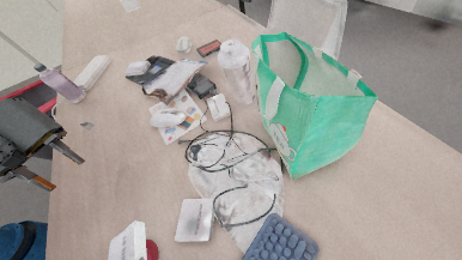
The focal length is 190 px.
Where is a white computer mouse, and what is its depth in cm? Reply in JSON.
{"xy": [176, 116], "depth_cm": 63.4}
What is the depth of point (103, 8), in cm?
148.1
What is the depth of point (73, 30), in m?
1.31
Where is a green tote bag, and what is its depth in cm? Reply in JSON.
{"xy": [305, 78], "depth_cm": 53.6}
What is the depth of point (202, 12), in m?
1.16
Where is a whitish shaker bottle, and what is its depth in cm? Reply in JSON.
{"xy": [239, 83], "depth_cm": 57.0}
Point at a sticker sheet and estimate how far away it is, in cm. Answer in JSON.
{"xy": [183, 100], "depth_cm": 71.9}
